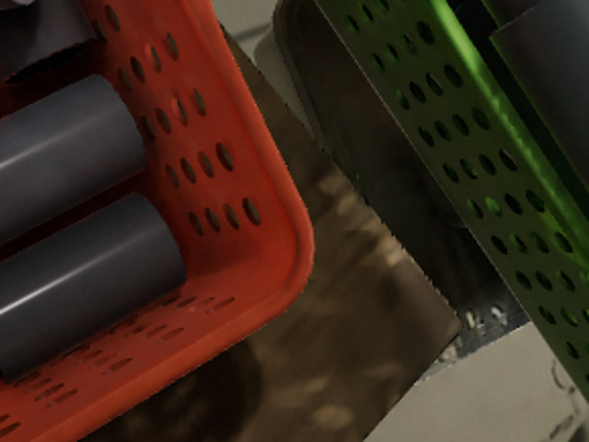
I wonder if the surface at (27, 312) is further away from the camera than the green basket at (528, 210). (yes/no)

No

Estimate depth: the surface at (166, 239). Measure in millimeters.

304 mm.

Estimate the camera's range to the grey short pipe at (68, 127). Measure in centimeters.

About 29.7 cm from the camera.

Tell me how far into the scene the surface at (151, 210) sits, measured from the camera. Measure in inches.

Somewhere near 12.0 in.

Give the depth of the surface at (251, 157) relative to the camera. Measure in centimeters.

Approximately 25.9 cm.

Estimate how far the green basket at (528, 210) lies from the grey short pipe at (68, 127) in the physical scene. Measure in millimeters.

Estimated: 138 mm.

